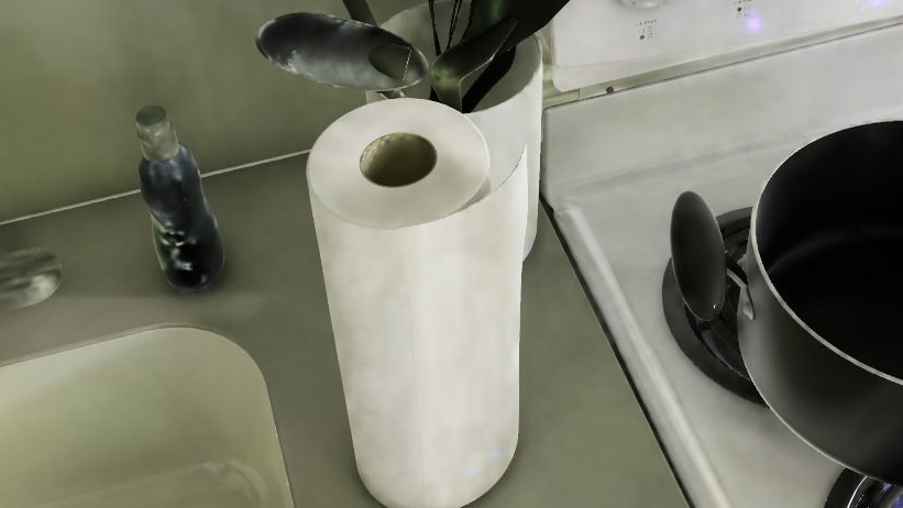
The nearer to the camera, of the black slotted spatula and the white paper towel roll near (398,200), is the white paper towel roll.
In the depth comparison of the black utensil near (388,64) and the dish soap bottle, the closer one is the black utensil.
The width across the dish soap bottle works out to 4.4 centimetres.
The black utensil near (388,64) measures 4.1 centimetres across.
